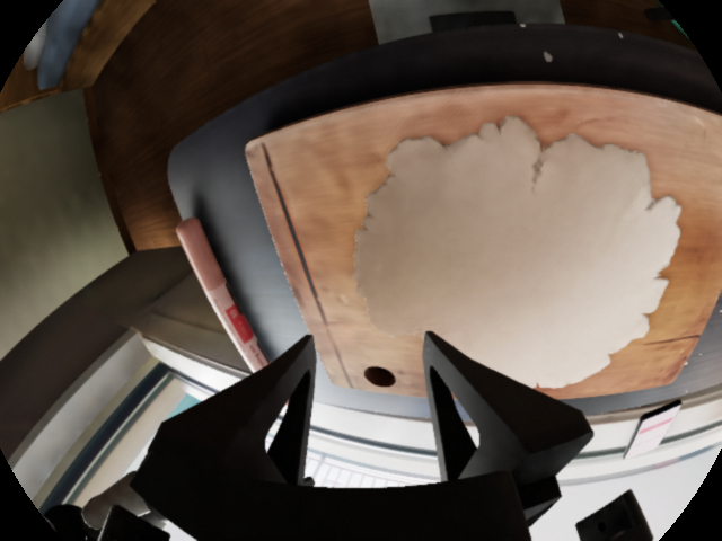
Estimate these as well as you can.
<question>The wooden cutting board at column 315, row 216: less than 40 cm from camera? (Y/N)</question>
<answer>Y.</answer>
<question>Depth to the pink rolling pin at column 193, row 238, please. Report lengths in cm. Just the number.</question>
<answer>25.0</answer>
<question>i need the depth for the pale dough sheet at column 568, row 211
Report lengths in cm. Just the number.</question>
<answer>12.8</answer>
